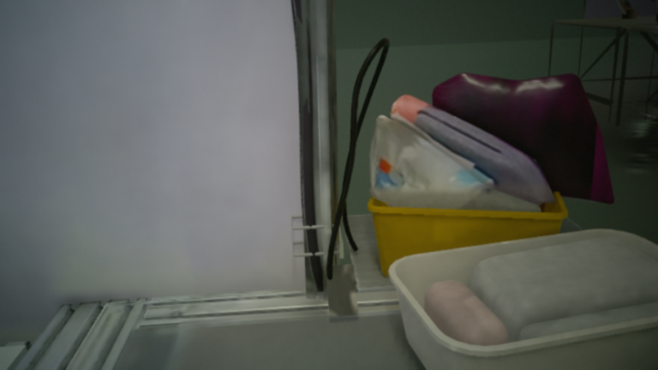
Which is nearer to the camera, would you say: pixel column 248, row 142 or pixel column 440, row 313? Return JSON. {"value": "pixel column 440, row 313"}
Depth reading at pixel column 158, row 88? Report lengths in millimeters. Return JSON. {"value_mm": 550}
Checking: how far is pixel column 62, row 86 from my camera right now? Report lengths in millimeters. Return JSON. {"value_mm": 538}
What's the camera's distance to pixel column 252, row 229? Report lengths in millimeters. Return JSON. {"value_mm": 612}
